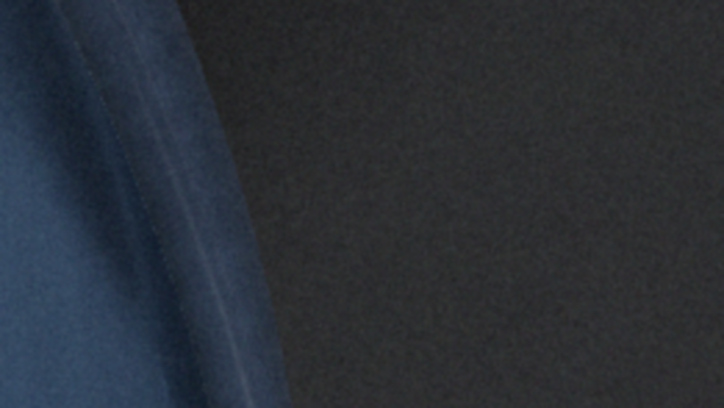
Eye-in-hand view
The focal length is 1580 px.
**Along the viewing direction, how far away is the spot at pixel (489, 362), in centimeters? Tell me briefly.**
About 19.0 cm.

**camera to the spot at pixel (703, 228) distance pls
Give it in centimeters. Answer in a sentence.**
It's 17.3 cm away.

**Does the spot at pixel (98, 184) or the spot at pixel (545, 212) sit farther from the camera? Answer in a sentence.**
The spot at pixel (545, 212) sits farther back.

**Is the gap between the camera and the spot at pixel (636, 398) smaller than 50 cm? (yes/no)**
Yes.

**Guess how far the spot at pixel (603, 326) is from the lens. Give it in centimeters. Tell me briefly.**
Around 18.3 cm.

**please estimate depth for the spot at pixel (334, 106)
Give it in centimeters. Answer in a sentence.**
Its depth is about 17.9 cm.

